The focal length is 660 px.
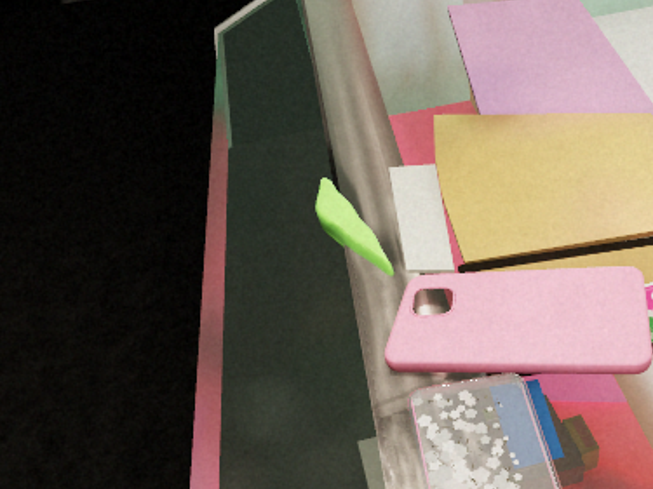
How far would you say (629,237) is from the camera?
1.415 feet

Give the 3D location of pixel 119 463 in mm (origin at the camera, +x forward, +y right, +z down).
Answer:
(1757, -517, 570)

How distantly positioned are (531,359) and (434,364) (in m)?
0.057

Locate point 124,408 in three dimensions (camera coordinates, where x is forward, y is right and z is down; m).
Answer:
(1.906, -0.540, 0.460)

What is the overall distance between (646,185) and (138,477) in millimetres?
1562

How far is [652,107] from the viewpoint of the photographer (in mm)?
544

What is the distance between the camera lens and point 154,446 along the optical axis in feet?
5.822

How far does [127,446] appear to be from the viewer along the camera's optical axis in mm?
1795

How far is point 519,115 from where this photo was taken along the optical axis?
1.843 ft

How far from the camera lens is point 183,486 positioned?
65.08 inches

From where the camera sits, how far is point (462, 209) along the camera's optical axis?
1.597ft

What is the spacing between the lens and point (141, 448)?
1780mm

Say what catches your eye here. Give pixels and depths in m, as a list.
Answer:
- pink phone case (551,308): 0.381 m
- tan card (598,183): 0.476 m

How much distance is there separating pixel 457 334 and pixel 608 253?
129 mm
